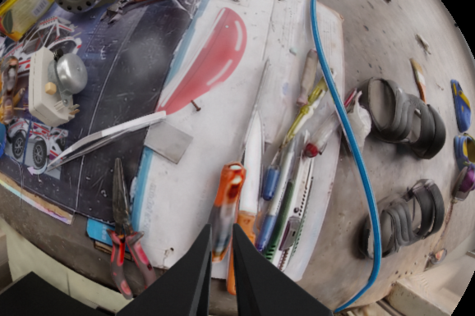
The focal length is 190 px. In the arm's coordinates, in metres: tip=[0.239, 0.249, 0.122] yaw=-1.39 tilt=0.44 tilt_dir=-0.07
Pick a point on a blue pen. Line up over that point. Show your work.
Blue pen: pixel (268, 226)
Spot straight below the gripper: (214, 209)
Offset right in the picture ≈ 0.053 m
Offset up in the picture ≈ -0.023 m
Picture right, in the arm's axes = (cos(yaw), sin(yaw)) = (cos(-1.39), sin(-1.39)) = (0.180, -0.984)
Picture up, in the arm's axes = (-sin(yaw), cos(yaw)) = (0.984, 0.180)
Move = offset right * picture right + offset up * picture up = 0.053 * (0.180, -0.984) + (-0.023) * (0.984, 0.180) = (-0.013, -0.056) m
Target = tip + move = (0.239, 0.249) + (-0.013, -0.056) = (0.226, 0.193) m
Length of the move = sqrt((-0.013)^2 + (-0.056)^2) = 0.057 m
Lined up before the move (within 0.02 m)? 0.057 >= 0.02, so no
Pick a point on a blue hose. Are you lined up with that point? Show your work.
Blue hose: pixel (376, 232)
Spot straight below the gripper: (214, 209)
Offset right in the picture ≈ 0.165 m
Offset up in the picture ≈ -0.034 m
Picture right, in the arm's axes = (cos(yaw), sin(yaw)) = (cos(-1.39), sin(-1.39)) = (0.180, -0.984)
Picture up, in the arm's axes = (-sin(yaw), cos(yaw)) = (0.984, 0.180)
Move = offset right * picture right + offset up * picture up = 0.165 * (0.180, -0.984) + (-0.034) * (0.984, 0.180) = (-0.004, -0.168) m
Target = tip + move = (0.239, 0.249) + (-0.004, -0.168) = (0.235, 0.081) m
Length of the move = sqrt((-0.004)^2 + (-0.168)^2) = 0.168 m
Lined up (within 0.02 m)? 0.168 >= 0.02, so no
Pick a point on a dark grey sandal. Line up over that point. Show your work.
Dark grey sandal: pixel (397, 231)
Spot straight below the gripper: (214, 209)
Offset right in the picture ≈ 0.246 m
Offset up in the picture ≈ -0.057 m
Picture right, in the arm's axes = (cos(yaw), sin(yaw)) = (cos(-1.39), sin(-1.39)) = (0.180, -0.984)
Picture up, in the arm's axes = (-sin(yaw), cos(yaw)) = (0.984, 0.180)
Move = offset right * picture right + offset up * picture up = 0.246 * (0.180, -0.984) + (-0.057) * (0.984, 0.180) = (-0.012, -0.252) m
Target = tip + move = (0.239, 0.249) + (-0.012, -0.252) = (0.227, -0.003) m
Length of the move = sqrt((-0.012)^2 + (-0.252)^2) = 0.252 m
Lined up before the move (within 0.02 m)? 0.252 >= 0.02, so no
